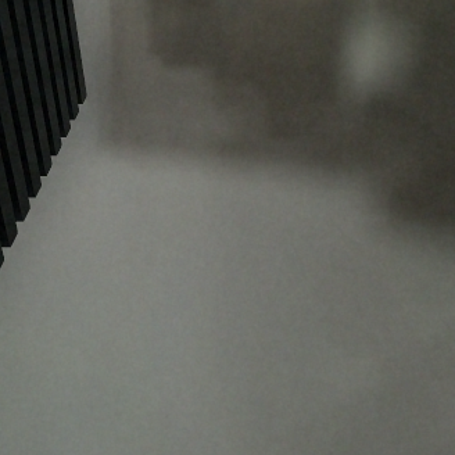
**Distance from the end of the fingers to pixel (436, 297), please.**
About 1.9 inches.

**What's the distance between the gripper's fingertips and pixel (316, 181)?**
About 1.2 inches from pixel (316, 181).

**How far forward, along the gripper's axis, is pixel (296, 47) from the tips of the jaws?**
It's 0.6 inches.

